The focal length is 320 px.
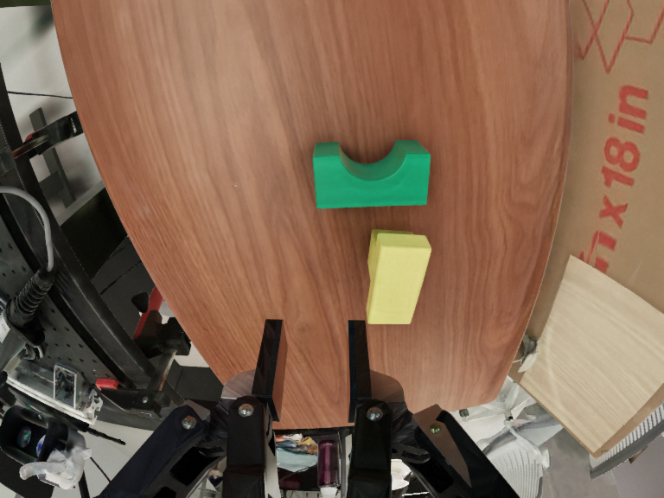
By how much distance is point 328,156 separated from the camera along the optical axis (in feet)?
0.505

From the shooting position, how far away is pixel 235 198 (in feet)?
0.650

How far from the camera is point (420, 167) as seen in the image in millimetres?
156

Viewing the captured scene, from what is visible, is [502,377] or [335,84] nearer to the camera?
[335,84]

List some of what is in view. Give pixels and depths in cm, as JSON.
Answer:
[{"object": "yellow block", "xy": [399, 306], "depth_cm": 18.9}, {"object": "green arch block", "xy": [410, 156], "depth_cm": 15.3}, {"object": "light wooden board", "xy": [590, 316], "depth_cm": 23.1}, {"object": "dark purple bottle", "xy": [329, 462], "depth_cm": 100.4}, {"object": "headset", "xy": [38, 437], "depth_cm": 26.2}]

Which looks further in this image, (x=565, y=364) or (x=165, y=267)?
(x=565, y=364)

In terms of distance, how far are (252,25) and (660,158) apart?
28.2cm

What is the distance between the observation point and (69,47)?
129 millimetres

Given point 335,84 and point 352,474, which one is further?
point 335,84

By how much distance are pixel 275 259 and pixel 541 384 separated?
0.359 meters

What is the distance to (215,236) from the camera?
0.704 ft

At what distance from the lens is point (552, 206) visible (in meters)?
0.198

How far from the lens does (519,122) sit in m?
0.166

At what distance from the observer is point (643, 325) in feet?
0.566

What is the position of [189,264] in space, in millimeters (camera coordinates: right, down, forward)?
(-111, 12, 229)

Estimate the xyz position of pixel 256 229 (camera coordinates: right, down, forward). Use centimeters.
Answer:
(-5.2, -1.3, 21.2)

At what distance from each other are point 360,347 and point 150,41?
20.0cm

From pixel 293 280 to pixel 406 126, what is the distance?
0.447 feet
